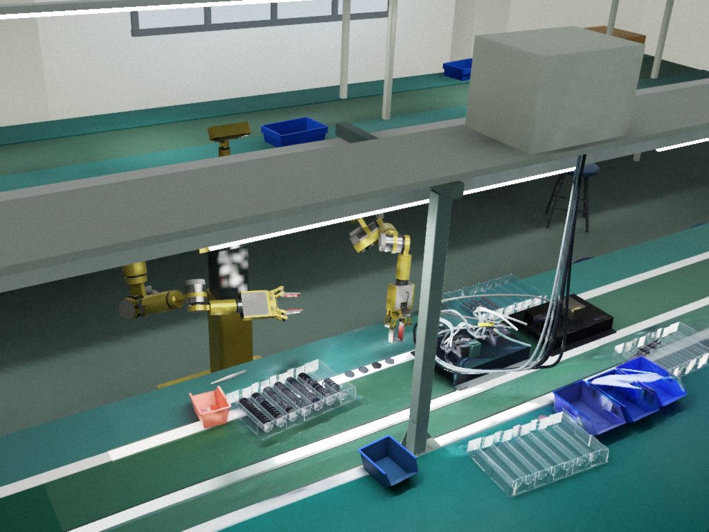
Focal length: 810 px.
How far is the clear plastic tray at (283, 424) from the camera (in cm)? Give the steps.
True size ~ 38.7 cm
Opposite edges: (239, 419), (344, 377)
Size in pixels = sqrt((344 - 239)**2 + (419 - 377)**2) = 113 px
Distance from the camera = focal length * true size / size in pixels = 810 * 38.7 / 113 = 277.4 cm
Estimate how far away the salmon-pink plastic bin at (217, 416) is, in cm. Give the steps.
True size ~ 11.7 cm
Opposite edges: (195, 412), (228, 401)
Size in pixels = sqrt((228 - 195)**2 + (412 - 401)**2) = 35 px
Distance from the camera = focal length * true size / size in pixels = 810 * 11.7 / 35 = 270.8 cm
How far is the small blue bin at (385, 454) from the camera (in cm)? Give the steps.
True size ~ 13.8 cm
Opposite edges: (367, 471), (408, 450)
Size in pixels = sqrt((408 - 367)**2 + (471 - 450)**2) = 46 px
Distance from the camera = focal length * true size / size in pixels = 810 * 13.8 / 46 = 243.0 cm
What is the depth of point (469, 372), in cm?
271.8
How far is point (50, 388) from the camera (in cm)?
395.3
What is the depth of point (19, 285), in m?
1.648
